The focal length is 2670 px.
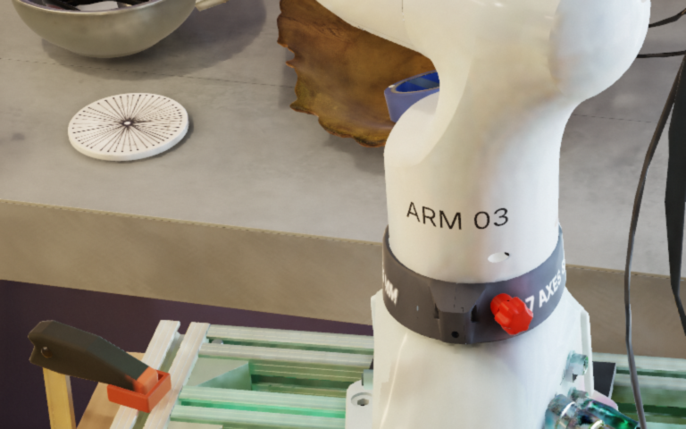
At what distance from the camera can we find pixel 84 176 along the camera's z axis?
7.352 ft

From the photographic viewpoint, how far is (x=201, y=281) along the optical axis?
86.74 inches

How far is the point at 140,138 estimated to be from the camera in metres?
2.271

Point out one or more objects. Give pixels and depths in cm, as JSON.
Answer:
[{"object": "white coaster", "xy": [129, 131], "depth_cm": 228.1}]

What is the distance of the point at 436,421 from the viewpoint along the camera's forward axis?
5.563ft

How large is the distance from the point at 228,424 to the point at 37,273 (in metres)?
0.461

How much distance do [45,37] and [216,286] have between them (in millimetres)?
324

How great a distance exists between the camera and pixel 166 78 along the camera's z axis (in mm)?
2372

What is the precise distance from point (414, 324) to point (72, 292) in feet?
3.903

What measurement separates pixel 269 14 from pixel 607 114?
364mm

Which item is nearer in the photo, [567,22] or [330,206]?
[567,22]

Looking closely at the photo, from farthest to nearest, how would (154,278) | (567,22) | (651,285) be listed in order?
1. (154,278)
2. (651,285)
3. (567,22)

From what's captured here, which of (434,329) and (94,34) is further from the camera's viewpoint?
(94,34)

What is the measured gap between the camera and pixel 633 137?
7.326ft

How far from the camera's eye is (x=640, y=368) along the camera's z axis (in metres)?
1.860

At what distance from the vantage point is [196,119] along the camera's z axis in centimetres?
230.8

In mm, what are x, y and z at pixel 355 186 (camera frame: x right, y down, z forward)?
(10, -23, 2199)

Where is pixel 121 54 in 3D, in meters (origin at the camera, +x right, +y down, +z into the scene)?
(-0.199, -0.144, 2.394)
